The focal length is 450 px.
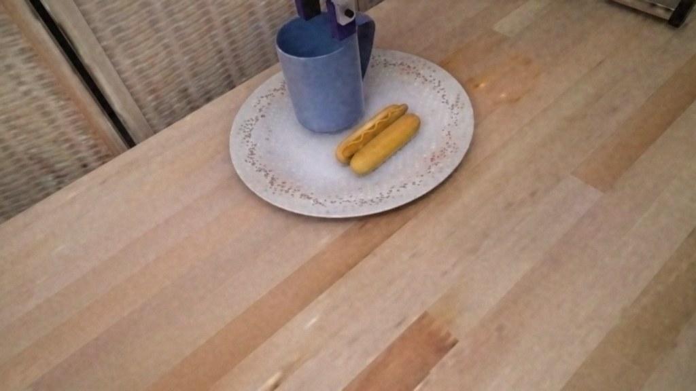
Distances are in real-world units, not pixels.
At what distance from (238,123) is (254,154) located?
0.172ft

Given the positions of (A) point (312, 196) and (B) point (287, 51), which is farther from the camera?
(B) point (287, 51)

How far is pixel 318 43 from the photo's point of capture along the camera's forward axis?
49.5 centimetres

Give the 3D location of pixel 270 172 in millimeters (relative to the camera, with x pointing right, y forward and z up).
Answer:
(-79, 462, 24)

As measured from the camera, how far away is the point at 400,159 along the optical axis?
46.5 centimetres

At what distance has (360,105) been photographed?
0.49 m

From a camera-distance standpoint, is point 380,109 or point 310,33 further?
point 380,109

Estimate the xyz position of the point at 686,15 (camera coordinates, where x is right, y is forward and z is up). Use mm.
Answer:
(402, 536, 215)

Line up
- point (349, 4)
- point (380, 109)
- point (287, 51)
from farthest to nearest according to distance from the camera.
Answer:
point (380, 109)
point (287, 51)
point (349, 4)

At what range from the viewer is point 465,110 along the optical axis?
0.48m

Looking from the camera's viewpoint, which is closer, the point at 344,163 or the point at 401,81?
the point at 344,163

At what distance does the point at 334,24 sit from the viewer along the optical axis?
14.93 inches

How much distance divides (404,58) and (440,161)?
0.17m

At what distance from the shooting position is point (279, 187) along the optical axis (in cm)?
44.5

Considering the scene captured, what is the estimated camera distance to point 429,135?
47.7cm

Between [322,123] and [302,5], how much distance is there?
122 millimetres

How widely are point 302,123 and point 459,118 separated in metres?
0.17

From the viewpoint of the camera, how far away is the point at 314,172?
18.41 inches

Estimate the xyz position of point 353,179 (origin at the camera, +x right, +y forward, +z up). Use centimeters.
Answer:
(0.6, 45.5, 1.6)

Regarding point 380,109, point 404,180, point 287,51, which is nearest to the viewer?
point 404,180

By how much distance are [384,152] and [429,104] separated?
0.320 ft

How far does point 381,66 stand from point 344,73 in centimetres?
12.3

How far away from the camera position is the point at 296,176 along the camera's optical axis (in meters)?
0.46
